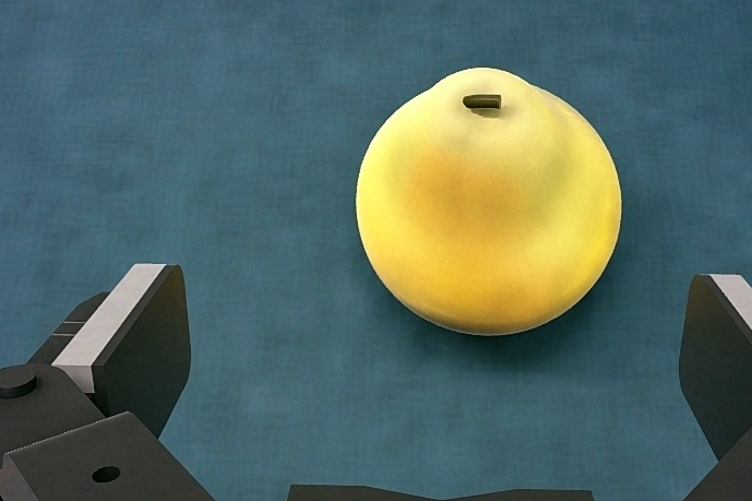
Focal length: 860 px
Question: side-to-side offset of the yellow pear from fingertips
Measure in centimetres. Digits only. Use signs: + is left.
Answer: -1.6

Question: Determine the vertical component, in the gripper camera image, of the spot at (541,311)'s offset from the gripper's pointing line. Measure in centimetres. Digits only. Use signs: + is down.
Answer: 3.8

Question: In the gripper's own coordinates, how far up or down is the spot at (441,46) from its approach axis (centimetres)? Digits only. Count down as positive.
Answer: -1.8

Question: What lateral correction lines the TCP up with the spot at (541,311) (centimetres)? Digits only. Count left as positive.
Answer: -3.0

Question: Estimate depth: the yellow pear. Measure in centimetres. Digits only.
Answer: 21.2

